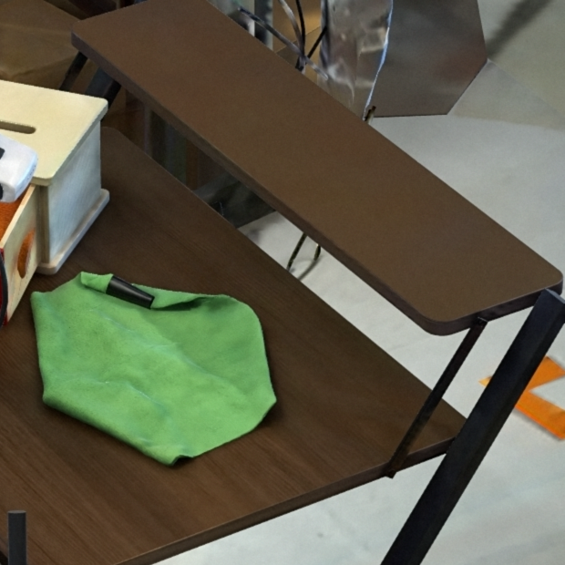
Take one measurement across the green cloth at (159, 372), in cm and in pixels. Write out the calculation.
Physical size ≈ 23.1 cm
Opposite edges: (38, 350), (274, 394)
Size in the image = sqrt((274 - 38)^2 + (394 - 350)^2) = 240 px
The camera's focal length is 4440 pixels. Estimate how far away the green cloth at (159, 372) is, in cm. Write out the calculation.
Depth = focal length * physical size / size in the image = 4440 * 23.1 / 240 = 427.4 cm
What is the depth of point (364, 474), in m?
3.960
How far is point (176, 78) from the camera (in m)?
4.274
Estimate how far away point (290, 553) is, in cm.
502.6
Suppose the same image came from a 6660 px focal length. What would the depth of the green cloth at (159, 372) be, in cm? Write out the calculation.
Depth = focal length * physical size / size in the image = 6660 * 23.1 / 240 = 641.0 cm
